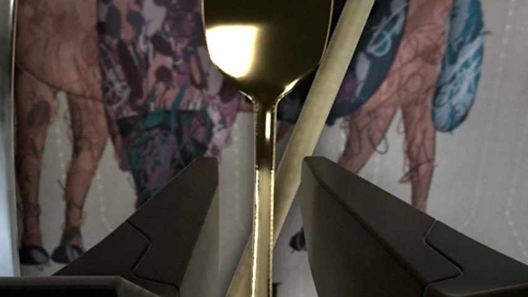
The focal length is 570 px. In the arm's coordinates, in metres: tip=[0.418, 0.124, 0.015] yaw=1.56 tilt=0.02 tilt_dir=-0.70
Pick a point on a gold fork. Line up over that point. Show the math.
Gold fork: pixel (260, 15)
Going straight down, the gripper lands at: (256, 164)
Offset right in the image ~ 0.000 m
Offset up in the image ~ 0.030 m
Image right, in the arm's axes = (cos(yaw), sin(yaw)) = (cos(1.56), sin(1.56)) = (0.011, 1.000)
Image up, in the arm's axes = (-sin(yaw), cos(yaw)) = (-1.000, 0.011)
Move = offset right * image right + offset up * image up = 0.000 * (0.011, 1.000) + 0.030 * (-1.000, 0.011) = (-0.030, 0.000) m
Goal = tip + move = (0.418, 0.124) + (-0.030, 0.000) = (0.388, 0.124) m
Length of the move = sqrt((-0.030)**2 + 0.000**2) = 0.030 m
Lined up before the move (within 0.02 m)? 0.030 >= 0.02, so no
